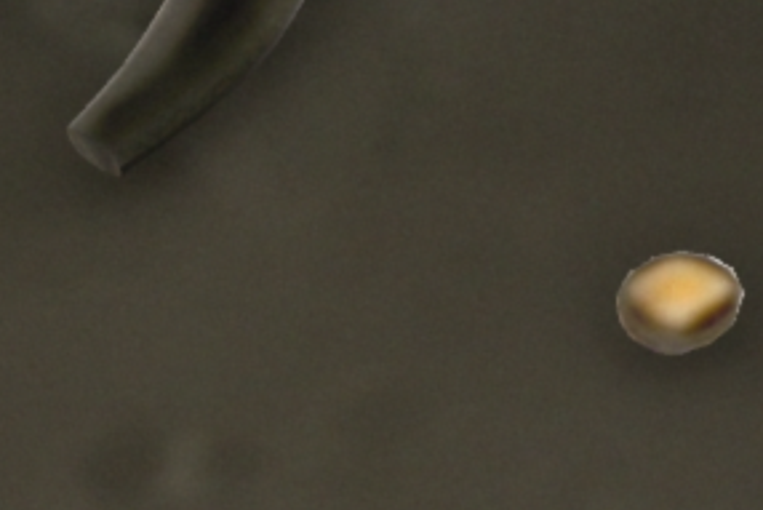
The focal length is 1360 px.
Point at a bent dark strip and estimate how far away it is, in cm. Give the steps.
Location: (212, 49)
Endpoints: (157, 11), (256, 68)
Span in the image = √((256 - 157)² + (68 - 11)²) = 114 px
Actual span ≈ 1.5 cm
Distance = focal length × actual span / span in the image = 1360 × 1.5 / 114 = 17.9 cm
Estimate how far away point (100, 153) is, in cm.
16.6
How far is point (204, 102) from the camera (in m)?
0.169
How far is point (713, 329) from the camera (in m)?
0.140
